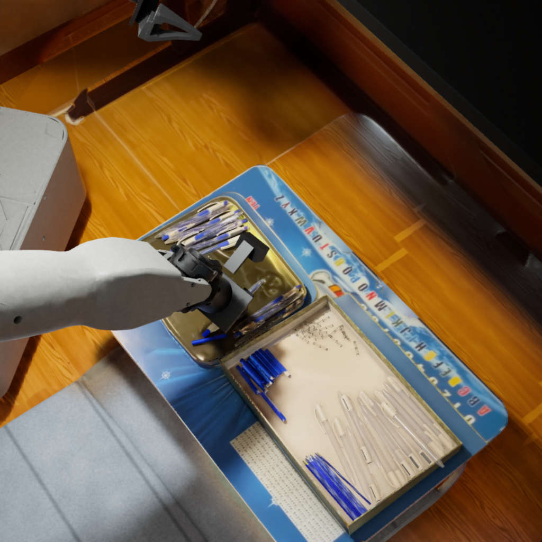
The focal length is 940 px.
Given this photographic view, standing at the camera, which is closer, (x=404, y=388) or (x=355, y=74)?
(x=404, y=388)

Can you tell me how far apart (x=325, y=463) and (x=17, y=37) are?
121.3 centimetres

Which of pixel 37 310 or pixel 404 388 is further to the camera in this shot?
pixel 404 388

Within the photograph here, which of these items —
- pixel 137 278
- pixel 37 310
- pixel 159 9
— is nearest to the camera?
pixel 37 310

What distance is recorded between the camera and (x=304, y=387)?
143.7 centimetres

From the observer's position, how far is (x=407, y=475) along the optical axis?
4.480ft

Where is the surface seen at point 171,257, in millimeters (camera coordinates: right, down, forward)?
(-133, -18, 1257)

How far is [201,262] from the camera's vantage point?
48.88 inches

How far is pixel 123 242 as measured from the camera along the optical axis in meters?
1.210

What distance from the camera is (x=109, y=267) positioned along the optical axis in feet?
3.748

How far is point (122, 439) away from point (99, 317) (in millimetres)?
495

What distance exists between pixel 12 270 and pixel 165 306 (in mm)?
220

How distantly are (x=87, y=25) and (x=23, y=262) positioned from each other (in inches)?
47.05

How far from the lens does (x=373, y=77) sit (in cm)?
198.0

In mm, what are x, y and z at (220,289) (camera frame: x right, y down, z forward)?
(-71, 27, 1328)

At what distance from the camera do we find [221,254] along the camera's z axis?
155.5cm

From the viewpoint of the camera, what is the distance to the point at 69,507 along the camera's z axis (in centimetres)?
151.4
